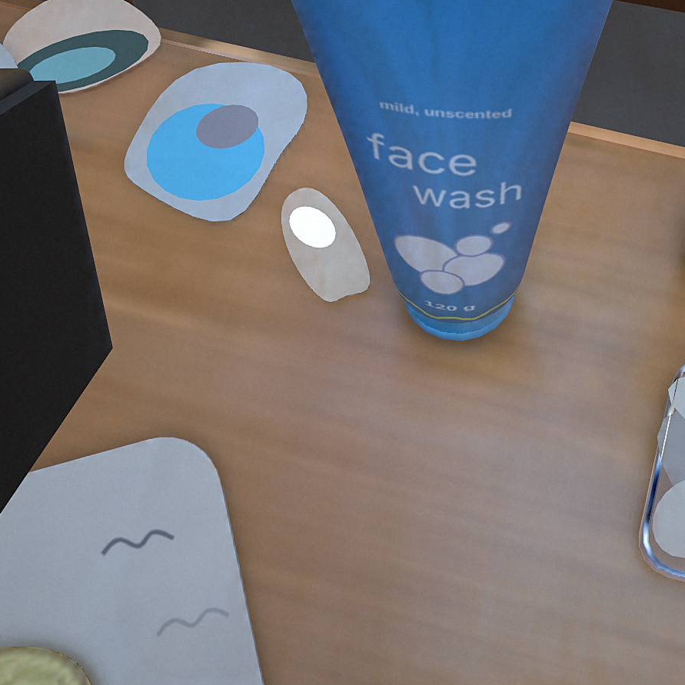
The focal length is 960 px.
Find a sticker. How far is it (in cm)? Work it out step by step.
Position in the image: (327, 251)
Edges: (292, 259), (352, 230)
Apparent size = sqrt((352 - 292)^2 + (259 - 230)^2) = 67 px
True size ≈ 2.3 cm
Depth = focal length * true size / apparent size = 960 * 2.3 / 67 = 33.0 cm
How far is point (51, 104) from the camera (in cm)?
8.7
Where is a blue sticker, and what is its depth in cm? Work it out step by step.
Position in the image: (241, 140)
Edges: (169, 205), (260, 63)
Apparent size = sqrt((260 - 169)^2 + (205 - 63)^2) = 169 px
True size ≈ 6.4 cm
Depth = focal length * true size / apparent size = 960 * 6.4 / 169 = 36.4 cm
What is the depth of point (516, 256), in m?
0.273
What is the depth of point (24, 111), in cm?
8.2
